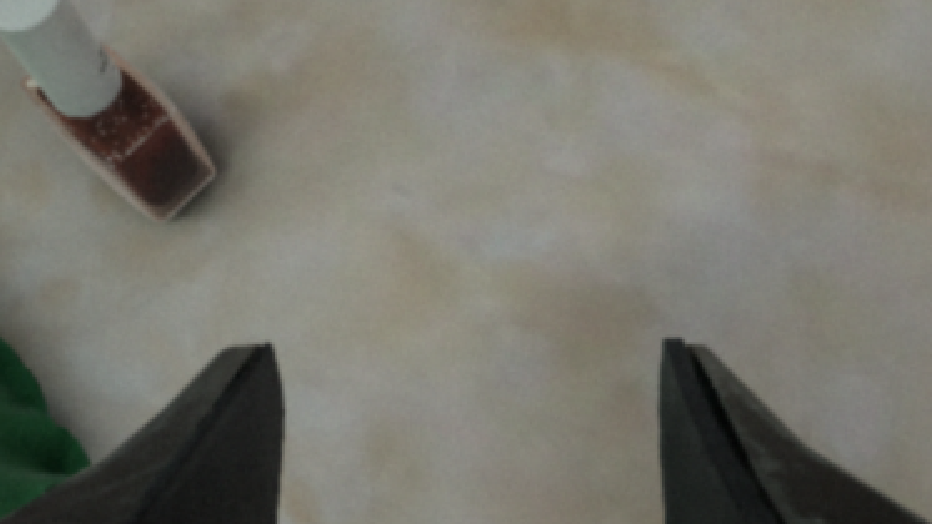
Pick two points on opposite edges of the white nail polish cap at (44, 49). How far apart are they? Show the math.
Physical span ≈ 1.6 cm
Edges: (22, 66), (85, 20)
Span in the image = √((85 - 22)² + (66 - 20)²) = 78 px
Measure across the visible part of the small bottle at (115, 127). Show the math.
Physical span ≈ 2.2 cm
Edges: (84, 159), (157, 87)
Span in the image = √((157 - 84)² + (159 - 87)²) = 103 px
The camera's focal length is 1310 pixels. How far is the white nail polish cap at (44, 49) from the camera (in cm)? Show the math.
Depth = focal length · physical span / span in the image = 1310 · 1.6 / 78 = 26.9 cm
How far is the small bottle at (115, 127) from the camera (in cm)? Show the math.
Depth = focal length · physical span / span in the image = 1310 · 2.2 / 103 = 28.0 cm
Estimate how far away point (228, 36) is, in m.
0.323
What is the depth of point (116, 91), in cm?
27.7
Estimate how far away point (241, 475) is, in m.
0.127
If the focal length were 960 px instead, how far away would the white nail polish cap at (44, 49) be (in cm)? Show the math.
Depth = focal length · physical span / span in the image = 960 · 1.6 / 78 = 19.7 cm
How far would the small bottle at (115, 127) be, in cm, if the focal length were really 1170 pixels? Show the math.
Depth = focal length · physical span / span in the image = 1170 · 2.2 / 103 = 25.0 cm
